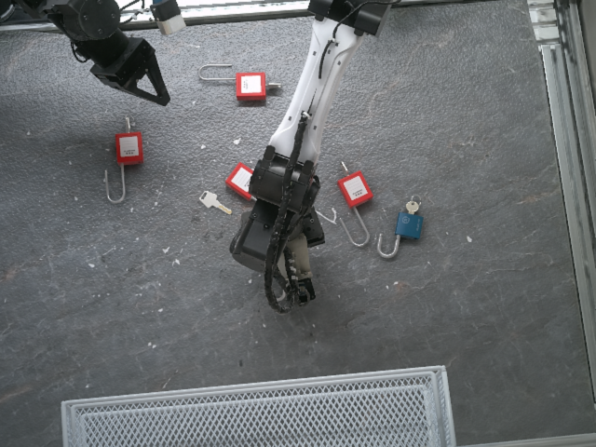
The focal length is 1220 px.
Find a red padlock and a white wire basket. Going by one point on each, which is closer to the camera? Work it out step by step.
Red padlock: at (250, 81), depth ≈ 185.7 cm
White wire basket: at (74, 420), depth ≈ 138.3 cm
Comparison: 138.3 < 185.7
Answer: white wire basket
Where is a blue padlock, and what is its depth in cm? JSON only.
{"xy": [404, 225], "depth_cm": 181.9}
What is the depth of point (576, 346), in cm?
180.0
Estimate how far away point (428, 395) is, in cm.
148.4
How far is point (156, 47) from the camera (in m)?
1.887
